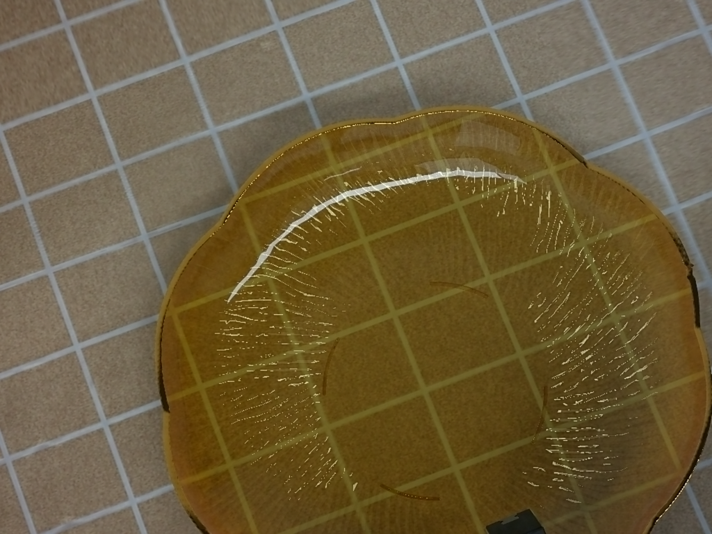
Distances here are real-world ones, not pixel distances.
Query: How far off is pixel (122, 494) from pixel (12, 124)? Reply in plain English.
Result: Looks like 190 mm.
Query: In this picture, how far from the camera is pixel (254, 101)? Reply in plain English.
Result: It's about 1128 mm away.
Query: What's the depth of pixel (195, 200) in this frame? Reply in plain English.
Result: It's about 1113 mm away.
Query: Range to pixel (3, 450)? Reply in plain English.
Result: Approximately 1083 mm.
